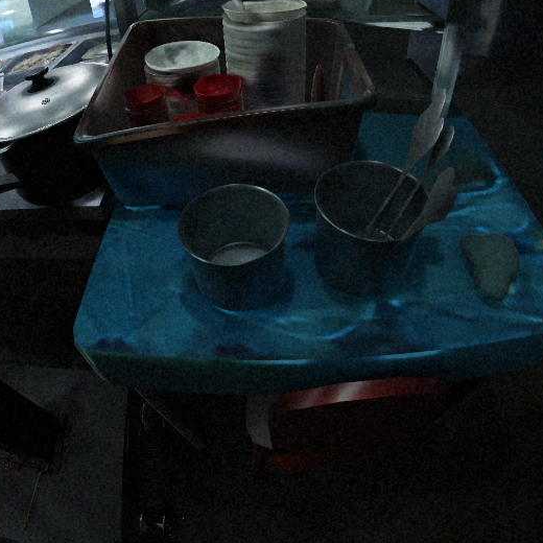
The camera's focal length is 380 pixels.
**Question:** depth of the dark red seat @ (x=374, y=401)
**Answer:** 44.7 centimeters.

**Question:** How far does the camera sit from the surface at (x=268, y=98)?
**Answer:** 63.4 centimeters.

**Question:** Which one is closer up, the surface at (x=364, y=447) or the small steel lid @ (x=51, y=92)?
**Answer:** The small steel lid @ (x=51, y=92).

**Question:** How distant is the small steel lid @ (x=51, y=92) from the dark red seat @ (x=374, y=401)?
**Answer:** 75.7 centimeters.

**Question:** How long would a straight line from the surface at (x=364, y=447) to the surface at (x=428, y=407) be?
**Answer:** 28.1 centimeters.

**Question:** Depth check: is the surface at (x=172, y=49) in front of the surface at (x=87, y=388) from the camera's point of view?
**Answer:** Yes.

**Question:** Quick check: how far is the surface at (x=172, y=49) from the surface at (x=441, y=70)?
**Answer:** 60.8 centimeters.

